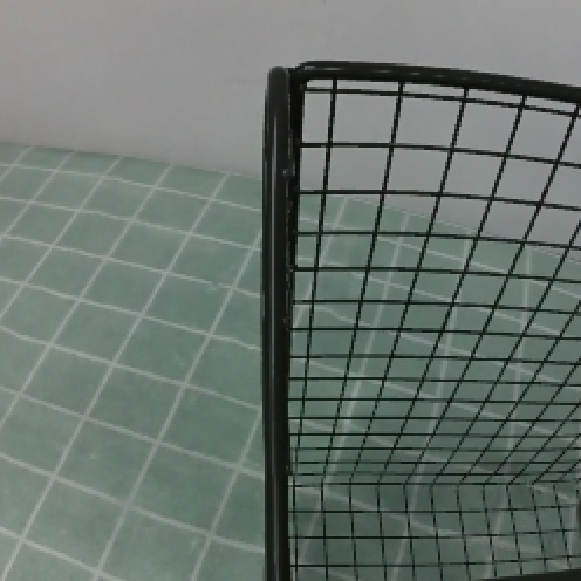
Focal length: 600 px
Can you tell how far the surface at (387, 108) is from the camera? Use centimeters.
38.9

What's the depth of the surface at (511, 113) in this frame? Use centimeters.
36.0

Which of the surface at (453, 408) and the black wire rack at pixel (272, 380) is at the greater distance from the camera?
surface at (453, 408)

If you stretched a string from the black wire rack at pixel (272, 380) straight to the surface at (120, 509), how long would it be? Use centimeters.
23.3

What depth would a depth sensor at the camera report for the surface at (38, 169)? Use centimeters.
47.6

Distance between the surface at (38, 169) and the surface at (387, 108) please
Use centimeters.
28.9

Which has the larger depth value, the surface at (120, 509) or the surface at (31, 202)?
surface at (31, 202)

